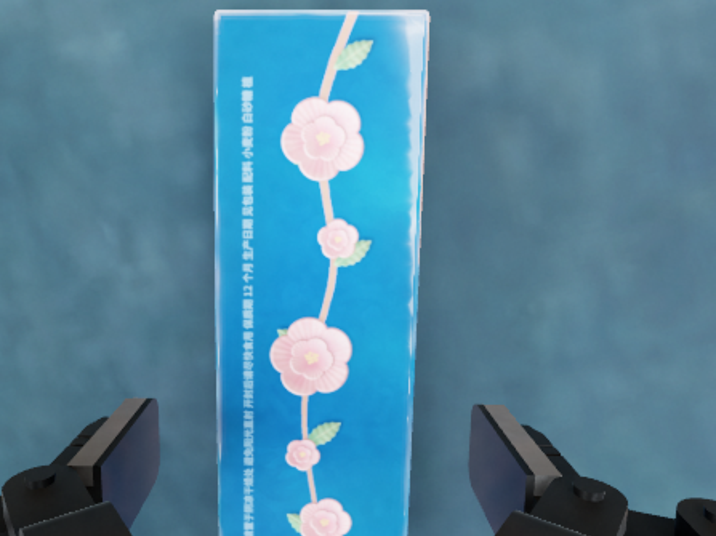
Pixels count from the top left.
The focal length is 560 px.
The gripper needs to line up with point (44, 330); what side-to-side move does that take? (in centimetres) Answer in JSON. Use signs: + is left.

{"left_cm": 9.5}

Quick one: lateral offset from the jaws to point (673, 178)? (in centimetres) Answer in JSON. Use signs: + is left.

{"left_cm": -11.7}

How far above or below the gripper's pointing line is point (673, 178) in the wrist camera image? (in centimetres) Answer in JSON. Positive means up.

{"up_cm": 6.5}

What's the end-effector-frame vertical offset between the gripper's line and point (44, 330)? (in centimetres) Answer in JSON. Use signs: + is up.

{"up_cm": 1.2}

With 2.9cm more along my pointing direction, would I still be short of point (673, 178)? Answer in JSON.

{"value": true}

